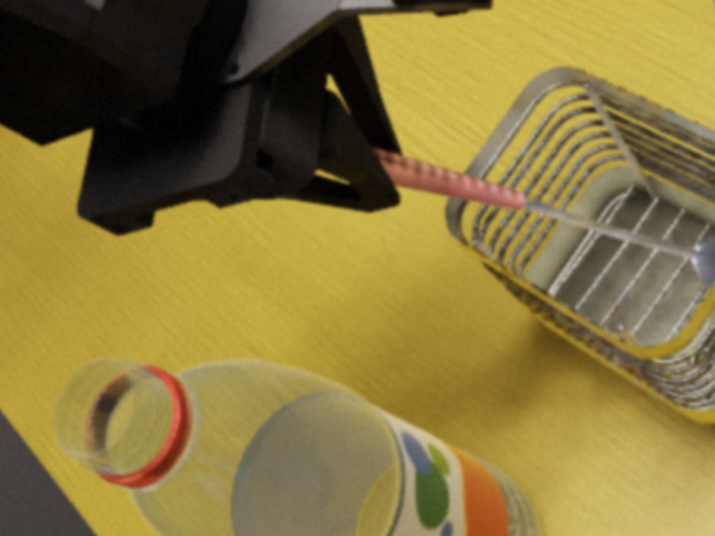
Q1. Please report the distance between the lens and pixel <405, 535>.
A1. 350 millimetres

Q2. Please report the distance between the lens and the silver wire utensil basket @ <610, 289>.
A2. 468 millimetres

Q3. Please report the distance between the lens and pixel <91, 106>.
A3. 292 millimetres

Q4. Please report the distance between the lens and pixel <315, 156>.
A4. 316 millimetres

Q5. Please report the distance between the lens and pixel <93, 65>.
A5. 274 millimetres

